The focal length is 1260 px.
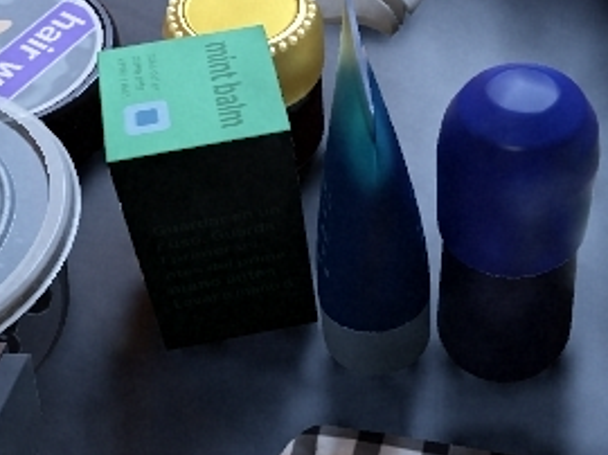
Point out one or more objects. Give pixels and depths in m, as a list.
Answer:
- small green box (188, 210): 0.358 m
- blue squeeze tube (356, 215): 0.327 m

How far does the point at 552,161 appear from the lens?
311mm

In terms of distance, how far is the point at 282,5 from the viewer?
1.351 feet

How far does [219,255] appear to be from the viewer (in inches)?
14.68

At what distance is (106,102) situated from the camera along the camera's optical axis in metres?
0.356

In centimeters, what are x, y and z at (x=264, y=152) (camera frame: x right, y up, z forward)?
(-1.0, 2.0, 34.7)

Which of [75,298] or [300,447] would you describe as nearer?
[300,447]

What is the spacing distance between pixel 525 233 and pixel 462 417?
0.246ft

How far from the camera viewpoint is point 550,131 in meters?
0.310

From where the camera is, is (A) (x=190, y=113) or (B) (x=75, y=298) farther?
(B) (x=75, y=298)

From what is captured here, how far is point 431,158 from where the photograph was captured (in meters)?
0.447

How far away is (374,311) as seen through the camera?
36.1 cm

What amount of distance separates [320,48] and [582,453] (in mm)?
154

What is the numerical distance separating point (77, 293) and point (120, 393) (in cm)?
4.4

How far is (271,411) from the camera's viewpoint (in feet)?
1.253

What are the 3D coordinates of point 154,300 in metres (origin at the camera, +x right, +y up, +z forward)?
(-0.045, -0.022, 0.382)

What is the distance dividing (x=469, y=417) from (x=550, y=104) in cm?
10.8
